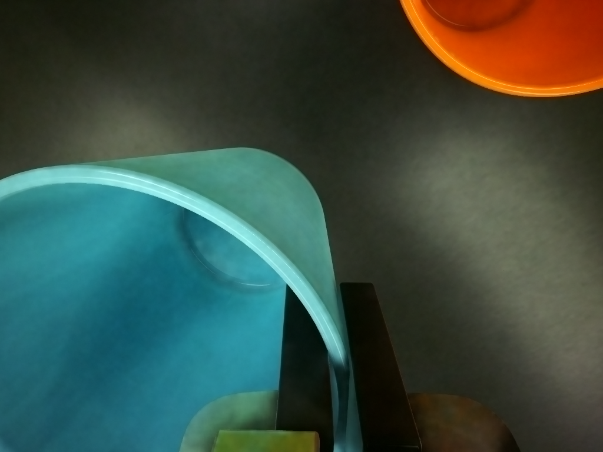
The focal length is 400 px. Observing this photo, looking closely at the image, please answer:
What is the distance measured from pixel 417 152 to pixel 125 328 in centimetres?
14.2

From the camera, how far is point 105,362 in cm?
10.6

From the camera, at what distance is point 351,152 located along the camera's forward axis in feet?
0.628

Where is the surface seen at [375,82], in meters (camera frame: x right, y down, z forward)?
(0.033, -0.063, 0.177)

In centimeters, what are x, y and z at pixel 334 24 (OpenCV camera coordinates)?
(1.4, -8.5, 16.9)

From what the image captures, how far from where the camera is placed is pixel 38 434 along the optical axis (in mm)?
87

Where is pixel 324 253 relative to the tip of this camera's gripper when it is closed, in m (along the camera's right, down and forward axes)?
(-0.001, -0.014, 0.001)

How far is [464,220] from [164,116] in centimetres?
15.6

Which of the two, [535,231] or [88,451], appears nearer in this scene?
[88,451]

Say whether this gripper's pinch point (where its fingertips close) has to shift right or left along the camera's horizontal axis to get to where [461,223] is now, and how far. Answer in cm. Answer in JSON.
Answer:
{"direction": "right", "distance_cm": 7.4}

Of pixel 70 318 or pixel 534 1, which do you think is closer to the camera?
pixel 70 318

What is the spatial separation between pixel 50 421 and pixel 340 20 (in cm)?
16.8

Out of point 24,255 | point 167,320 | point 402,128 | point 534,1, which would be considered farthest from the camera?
point 402,128

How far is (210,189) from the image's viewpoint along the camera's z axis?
0.198ft

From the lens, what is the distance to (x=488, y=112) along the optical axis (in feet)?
0.577

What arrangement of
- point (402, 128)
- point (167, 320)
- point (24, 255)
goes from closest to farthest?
1. point (24, 255)
2. point (167, 320)
3. point (402, 128)

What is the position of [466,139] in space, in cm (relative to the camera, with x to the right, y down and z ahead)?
(7.4, -3.9, 18.2)

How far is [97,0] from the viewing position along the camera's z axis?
17.7 centimetres

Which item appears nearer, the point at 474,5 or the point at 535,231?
the point at 474,5

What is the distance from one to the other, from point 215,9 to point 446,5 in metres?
0.095

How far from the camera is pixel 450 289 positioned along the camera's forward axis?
216 mm

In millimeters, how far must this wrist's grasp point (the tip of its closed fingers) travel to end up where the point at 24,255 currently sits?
65

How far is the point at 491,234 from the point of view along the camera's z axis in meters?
0.200

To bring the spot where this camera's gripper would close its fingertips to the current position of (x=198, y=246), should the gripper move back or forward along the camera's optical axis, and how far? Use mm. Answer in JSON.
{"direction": "forward", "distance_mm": 66}

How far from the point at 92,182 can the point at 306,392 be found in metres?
0.041

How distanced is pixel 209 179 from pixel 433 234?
0.161 metres

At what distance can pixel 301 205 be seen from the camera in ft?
0.307
